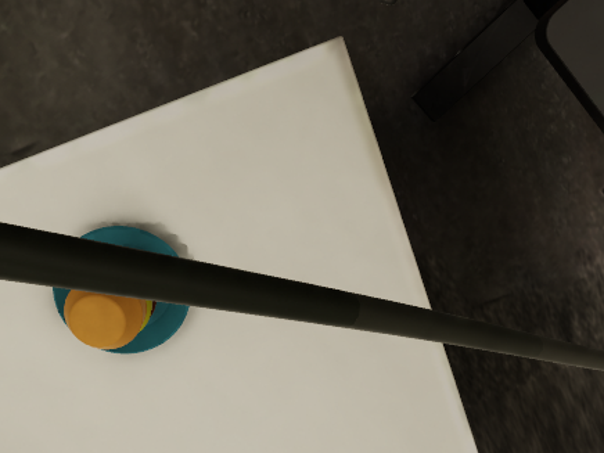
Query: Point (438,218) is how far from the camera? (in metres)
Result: 1.22
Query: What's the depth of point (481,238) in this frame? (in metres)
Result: 1.24
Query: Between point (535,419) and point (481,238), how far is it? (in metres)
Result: 0.50
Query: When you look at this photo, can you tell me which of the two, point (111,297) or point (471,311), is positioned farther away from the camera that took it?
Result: point (471,311)
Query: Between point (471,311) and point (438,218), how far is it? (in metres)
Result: 0.24
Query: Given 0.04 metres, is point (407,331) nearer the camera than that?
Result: no
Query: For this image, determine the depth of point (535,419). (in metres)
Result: 1.36
